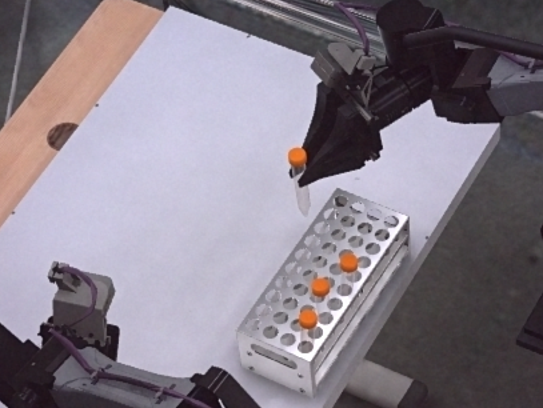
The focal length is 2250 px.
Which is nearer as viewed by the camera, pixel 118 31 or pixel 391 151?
pixel 391 151

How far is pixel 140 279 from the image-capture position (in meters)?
2.792

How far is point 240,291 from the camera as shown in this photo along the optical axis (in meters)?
2.770

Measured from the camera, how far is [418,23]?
250.8 cm

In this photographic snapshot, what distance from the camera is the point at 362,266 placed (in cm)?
272.1

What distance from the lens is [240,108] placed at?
2956 mm

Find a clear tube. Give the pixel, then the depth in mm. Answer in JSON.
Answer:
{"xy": [303, 192], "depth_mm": 2608}

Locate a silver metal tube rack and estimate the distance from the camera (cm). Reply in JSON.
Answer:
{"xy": [270, 348], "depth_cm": 262.8}

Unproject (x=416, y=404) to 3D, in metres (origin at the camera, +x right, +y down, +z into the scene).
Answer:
(0.221, 0.305, 3.411)

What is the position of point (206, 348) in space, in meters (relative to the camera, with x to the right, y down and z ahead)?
(-0.079, 0.175, 2.719)

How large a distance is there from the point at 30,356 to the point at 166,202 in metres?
0.554

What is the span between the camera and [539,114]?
12.426 feet

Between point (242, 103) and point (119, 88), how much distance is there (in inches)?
6.59

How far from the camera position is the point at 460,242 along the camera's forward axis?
3.632 m

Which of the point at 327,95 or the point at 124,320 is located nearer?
the point at 327,95

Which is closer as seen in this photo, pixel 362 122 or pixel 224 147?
pixel 362 122

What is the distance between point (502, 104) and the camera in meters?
2.511

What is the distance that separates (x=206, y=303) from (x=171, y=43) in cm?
43.9

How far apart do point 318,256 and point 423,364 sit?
0.758m
